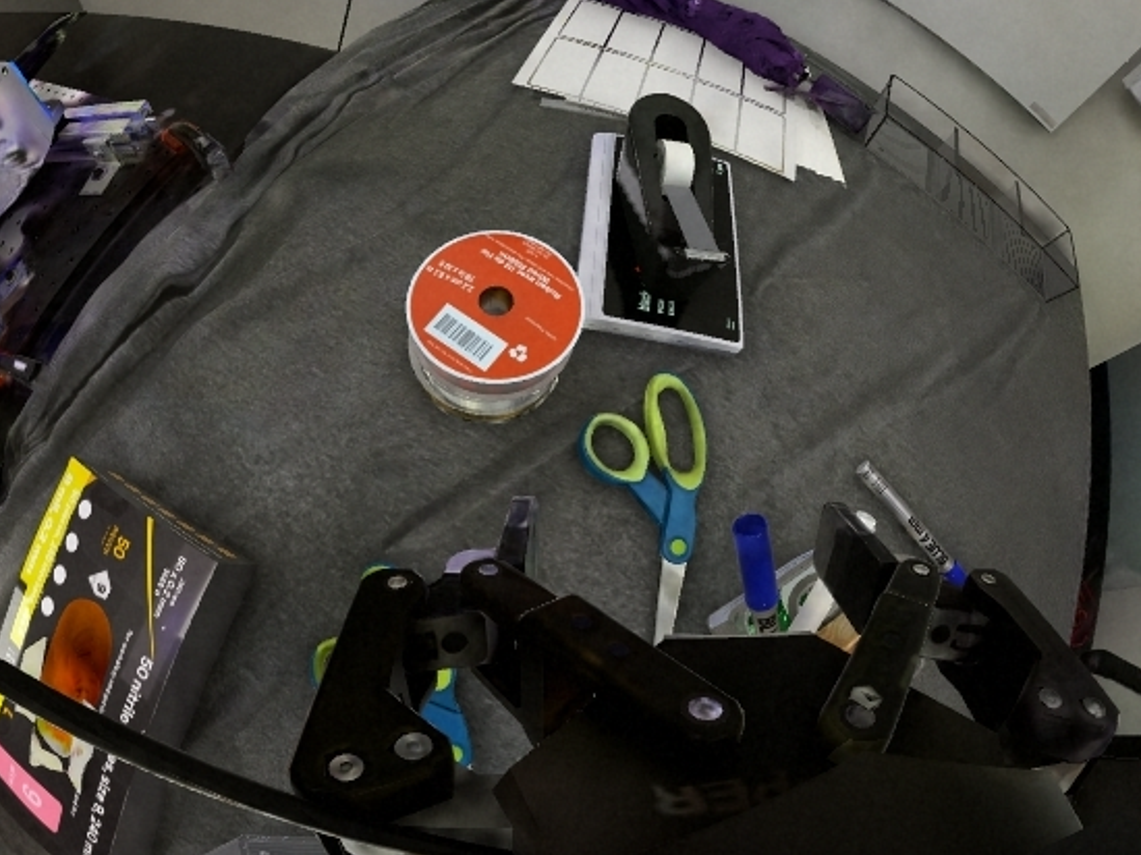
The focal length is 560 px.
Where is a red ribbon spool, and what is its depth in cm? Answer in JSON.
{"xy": [451, 289], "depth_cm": 29.3}
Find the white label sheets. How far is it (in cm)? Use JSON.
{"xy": [583, 61], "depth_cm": 44.7}
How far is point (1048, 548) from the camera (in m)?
0.407
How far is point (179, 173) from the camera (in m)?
0.359
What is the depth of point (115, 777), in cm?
20.6
